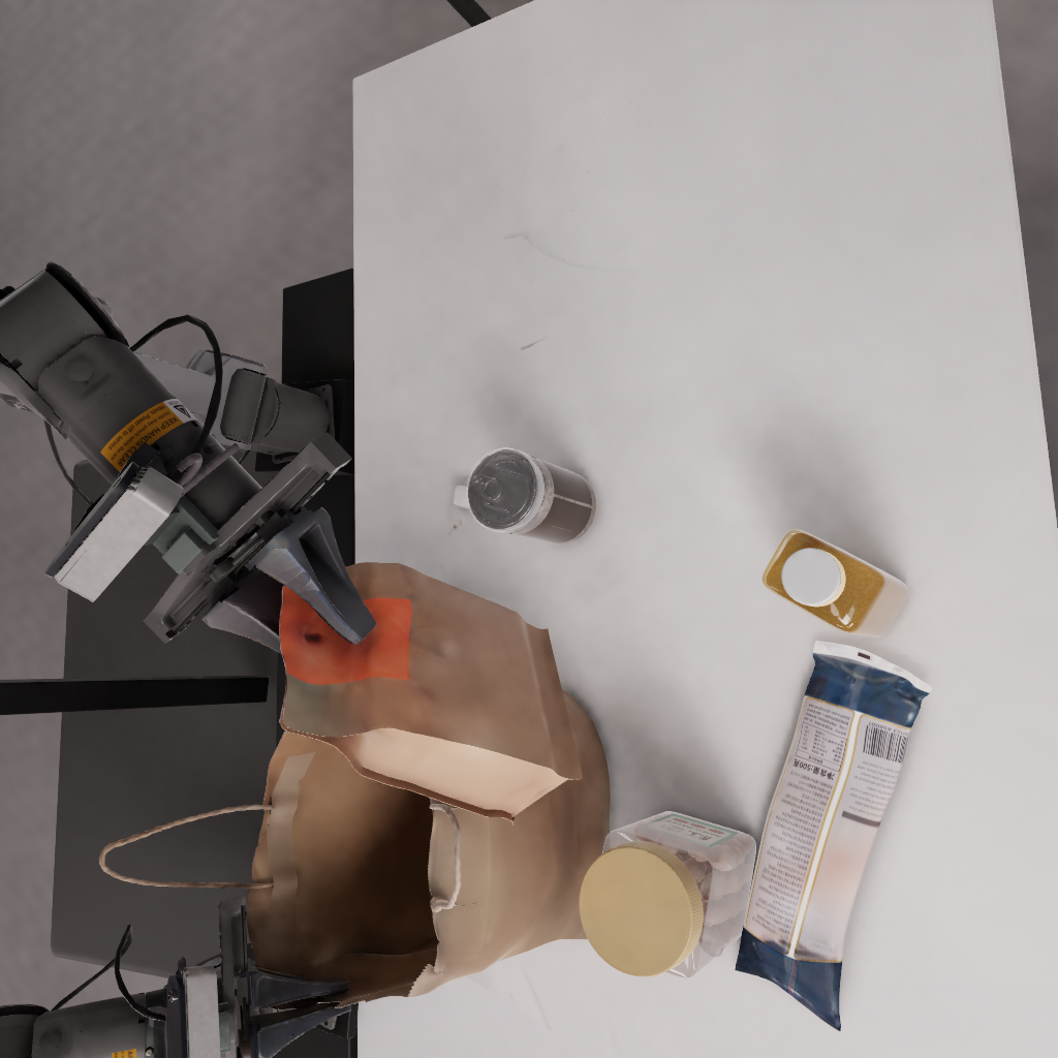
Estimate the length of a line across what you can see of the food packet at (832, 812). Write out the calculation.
Real size ≈ 28.7 cm
Edge pixels: (785, 992), (875, 655)
Apparent size = √((875 - 785)² + (992 - 655)²) = 349 px
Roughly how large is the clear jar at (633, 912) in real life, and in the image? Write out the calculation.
Real size ≈ 9.5 cm
Edge pixels: (586, 936), (695, 881)
Apparent size = √((695 - 586)² + (936 - 881)²) = 122 px
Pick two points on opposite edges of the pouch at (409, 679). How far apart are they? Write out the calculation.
Real size ≈ 18.2 cm
Edge pixels: (280, 637), (572, 732)
Apparent size = √((572 - 280)² + (732 - 637)²) = 307 px
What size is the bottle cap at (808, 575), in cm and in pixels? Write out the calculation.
Real size ≈ 4.5 cm
Edge pixels: (782, 569), (845, 585)
Apparent size = √((845 - 782)² + (585 - 569)²) = 65 px
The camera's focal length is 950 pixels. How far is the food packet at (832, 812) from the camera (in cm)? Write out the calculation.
Depth = focal length · real size / apparent size = 950 · 28.7 / 349 = 78.1 cm
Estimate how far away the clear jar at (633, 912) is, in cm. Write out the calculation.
Depth = focal length · real size / apparent size = 950 · 9.5 / 122 = 74.0 cm
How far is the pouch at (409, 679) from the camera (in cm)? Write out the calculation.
Depth = focal length · real size / apparent size = 950 · 18.2 / 307 = 56.3 cm
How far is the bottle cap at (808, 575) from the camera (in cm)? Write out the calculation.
Depth = focal length · real size / apparent size = 950 · 4.5 / 65 = 65.8 cm
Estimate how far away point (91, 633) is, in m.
1.39
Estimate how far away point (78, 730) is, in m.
1.38
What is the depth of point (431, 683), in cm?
52.1
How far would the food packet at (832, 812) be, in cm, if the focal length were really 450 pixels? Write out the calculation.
Depth = focal length · real size / apparent size = 450 · 28.7 / 349 = 37.0 cm
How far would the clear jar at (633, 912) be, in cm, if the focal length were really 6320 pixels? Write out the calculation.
Depth = focal length · real size / apparent size = 6320 · 9.5 / 122 = 492.1 cm
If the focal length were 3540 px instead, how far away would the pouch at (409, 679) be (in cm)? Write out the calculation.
Depth = focal length · real size / apparent size = 3540 · 18.2 / 307 = 209.9 cm
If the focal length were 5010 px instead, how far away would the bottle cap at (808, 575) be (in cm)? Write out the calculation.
Depth = focal length · real size / apparent size = 5010 · 4.5 / 65 = 346.8 cm
